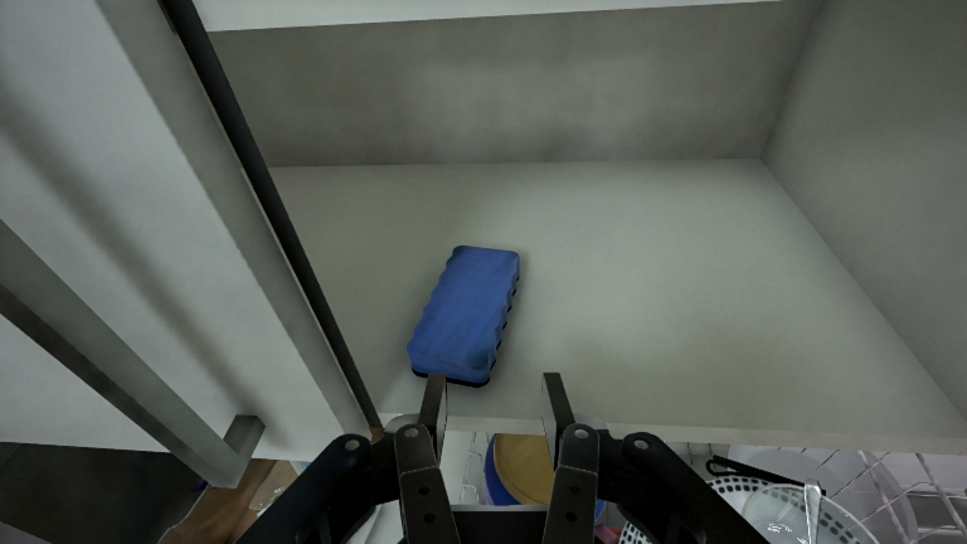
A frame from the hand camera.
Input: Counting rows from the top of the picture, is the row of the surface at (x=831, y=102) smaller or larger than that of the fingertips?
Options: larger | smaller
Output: smaller
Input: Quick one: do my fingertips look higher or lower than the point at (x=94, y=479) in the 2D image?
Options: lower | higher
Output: higher
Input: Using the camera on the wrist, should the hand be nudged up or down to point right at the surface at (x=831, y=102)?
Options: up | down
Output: up
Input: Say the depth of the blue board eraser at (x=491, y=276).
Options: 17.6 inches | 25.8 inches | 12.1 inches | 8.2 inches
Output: 12.1 inches
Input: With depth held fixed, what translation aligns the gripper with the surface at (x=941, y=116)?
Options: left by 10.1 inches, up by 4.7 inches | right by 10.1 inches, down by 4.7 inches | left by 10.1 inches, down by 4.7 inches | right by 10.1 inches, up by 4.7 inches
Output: right by 10.1 inches, up by 4.7 inches
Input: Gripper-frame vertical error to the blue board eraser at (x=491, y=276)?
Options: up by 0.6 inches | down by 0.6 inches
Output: up by 0.6 inches
